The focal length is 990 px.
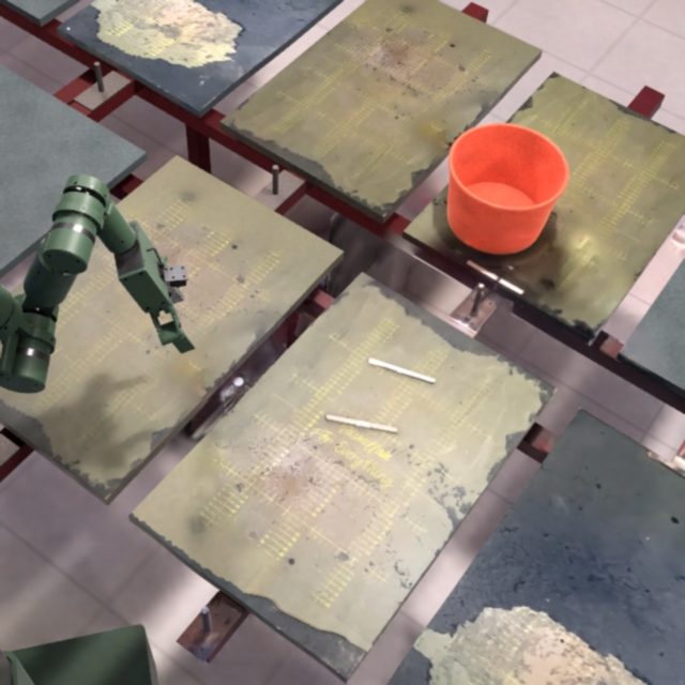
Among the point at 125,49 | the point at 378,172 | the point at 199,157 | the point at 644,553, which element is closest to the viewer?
the point at 644,553

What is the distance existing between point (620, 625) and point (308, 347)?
0.684 m

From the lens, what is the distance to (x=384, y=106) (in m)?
2.123

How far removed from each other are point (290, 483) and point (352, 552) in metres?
0.153

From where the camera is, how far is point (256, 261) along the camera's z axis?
185.8 centimetres

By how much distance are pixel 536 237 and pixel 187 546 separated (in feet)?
2.901

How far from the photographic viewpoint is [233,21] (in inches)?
88.74

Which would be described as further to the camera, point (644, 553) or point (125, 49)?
point (125, 49)

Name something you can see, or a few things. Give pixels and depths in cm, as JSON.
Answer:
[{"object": "orange bucket", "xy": [487, 208], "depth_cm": 178.9}, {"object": "rectangular plate", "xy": [481, 301], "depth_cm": 185.8}, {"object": "wooden stick", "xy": [355, 423], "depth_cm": 166.7}]

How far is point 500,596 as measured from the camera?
1512mm

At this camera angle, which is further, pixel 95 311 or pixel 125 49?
pixel 125 49

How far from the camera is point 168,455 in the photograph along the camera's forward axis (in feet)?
8.695

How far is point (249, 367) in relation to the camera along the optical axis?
2.826m

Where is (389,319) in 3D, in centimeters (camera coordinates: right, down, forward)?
(8.4, -4.2, 180.0)

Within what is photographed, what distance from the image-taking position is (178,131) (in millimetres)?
3352

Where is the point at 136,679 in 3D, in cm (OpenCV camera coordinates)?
(-41.5, 67.8, 200.3)

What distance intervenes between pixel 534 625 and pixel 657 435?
4.691 ft

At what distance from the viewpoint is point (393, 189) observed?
78.14 inches
